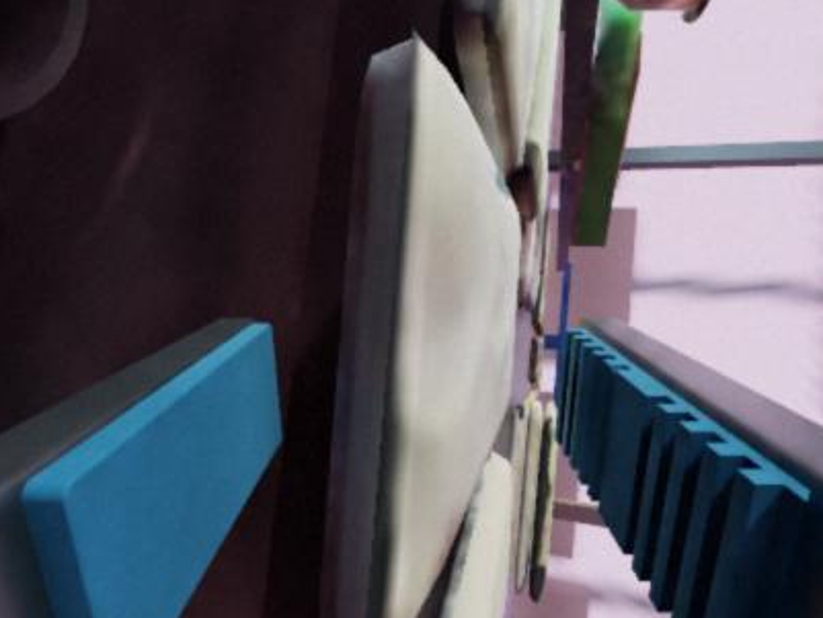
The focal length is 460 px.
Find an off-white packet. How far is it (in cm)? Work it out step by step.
Pixel: (530, 467)
Endpoints: (520, 593), (536, 400)
Span in pixels = √((536 − 520)² + (593 − 400)²) = 194 px
True span ≈ 17.9 cm
Depth = focal length × true span ÷ span in pixels = 460 × 17.9 ÷ 194 = 42.4 cm
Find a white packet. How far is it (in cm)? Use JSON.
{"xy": [409, 222], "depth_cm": 6.8}
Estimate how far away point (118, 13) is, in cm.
17.6
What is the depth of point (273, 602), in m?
0.115
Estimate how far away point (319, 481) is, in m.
0.115
